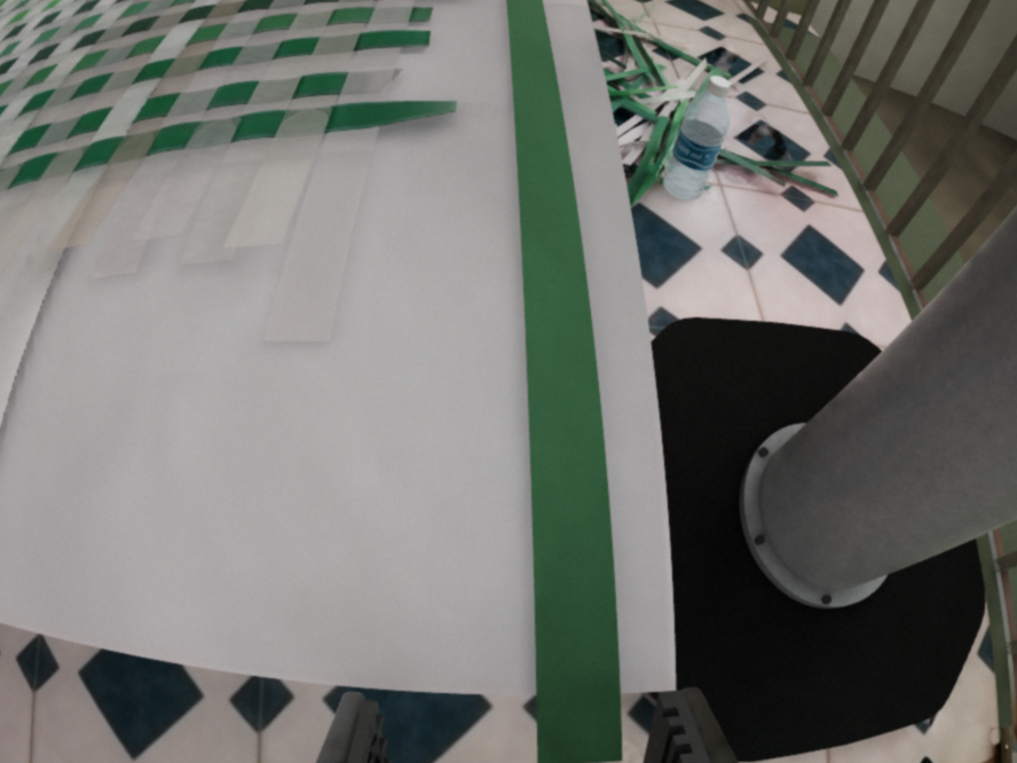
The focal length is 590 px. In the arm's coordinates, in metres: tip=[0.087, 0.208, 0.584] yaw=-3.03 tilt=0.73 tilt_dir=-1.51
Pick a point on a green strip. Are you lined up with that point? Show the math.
Green strip: at (553, 369)
Spot straight below the gripper: (476, 698)
Offset right in the image ≈ 0.009 m
Offset up in the image ≈ 0.083 m
Image right, in the arm's axes = (cos(yaw), sin(yaw)) = (cos(-3.03), sin(-3.03)) = (-0.994, -0.111)
Image up, in the arm's axes = (-sin(yaw), cos(yaw)) = (0.111, -0.994)
Move = offset right × image right + offset up × image up = 0.009 × (-0.994, -0.111) + 0.083 × (0.111, -0.994) = (0.000, -0.084) m
New position = tip + move = (0.087, 0.208) + (0.000, -0.084) = (0.087, 0.124) m
Length of the move = √(0.000² + (-0.084)²) = 0.084 m
Lined up (within 0.02 m)? 0.084 ≥ 0.02, so no
